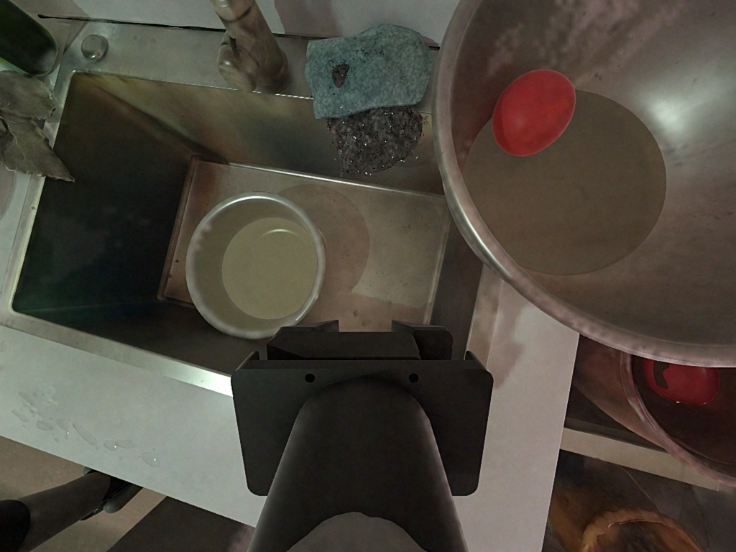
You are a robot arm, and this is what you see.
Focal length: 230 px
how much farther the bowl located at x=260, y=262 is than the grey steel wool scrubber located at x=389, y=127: 19.0 centimetres.
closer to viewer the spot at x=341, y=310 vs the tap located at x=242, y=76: The tap located at x=242, y=76.
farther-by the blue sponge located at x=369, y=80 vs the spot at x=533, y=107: 4.3 centimetres.
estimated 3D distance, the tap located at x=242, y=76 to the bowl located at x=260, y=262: 28.8 centimetres.
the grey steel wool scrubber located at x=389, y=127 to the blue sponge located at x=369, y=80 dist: 4.7 centimetres.
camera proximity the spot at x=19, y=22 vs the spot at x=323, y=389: The spot at x=323, y=389.
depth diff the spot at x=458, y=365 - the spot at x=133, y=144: -31.8 centimetres.
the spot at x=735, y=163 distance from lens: 19.4 centimetres.
